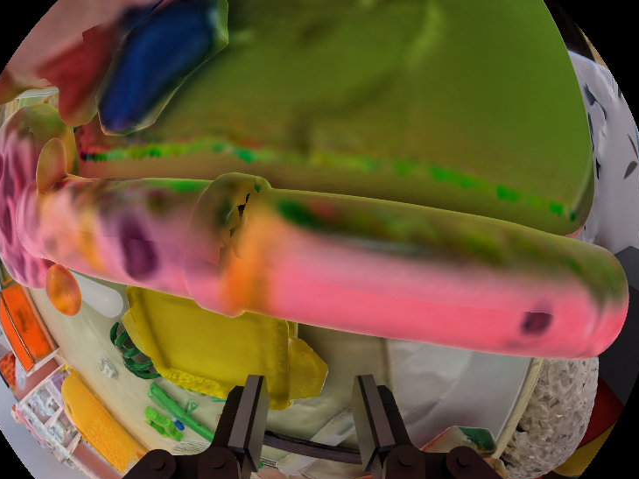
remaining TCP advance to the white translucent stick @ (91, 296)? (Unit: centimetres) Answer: 3.4 cm
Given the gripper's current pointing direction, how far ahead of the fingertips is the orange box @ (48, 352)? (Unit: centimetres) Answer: 6.6 cm
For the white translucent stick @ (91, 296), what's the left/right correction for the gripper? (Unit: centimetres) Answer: 14.3 cm to the left
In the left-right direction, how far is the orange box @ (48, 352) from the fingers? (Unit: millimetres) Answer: 367 mm to the left
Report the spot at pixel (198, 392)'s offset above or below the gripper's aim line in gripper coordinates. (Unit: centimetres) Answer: 4.7 cm down
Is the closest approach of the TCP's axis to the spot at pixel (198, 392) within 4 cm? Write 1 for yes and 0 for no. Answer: 0
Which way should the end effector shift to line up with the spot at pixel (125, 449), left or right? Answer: Left
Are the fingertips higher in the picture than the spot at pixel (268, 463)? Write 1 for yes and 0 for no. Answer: 1
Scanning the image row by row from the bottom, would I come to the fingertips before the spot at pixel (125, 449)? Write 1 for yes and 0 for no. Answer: 0
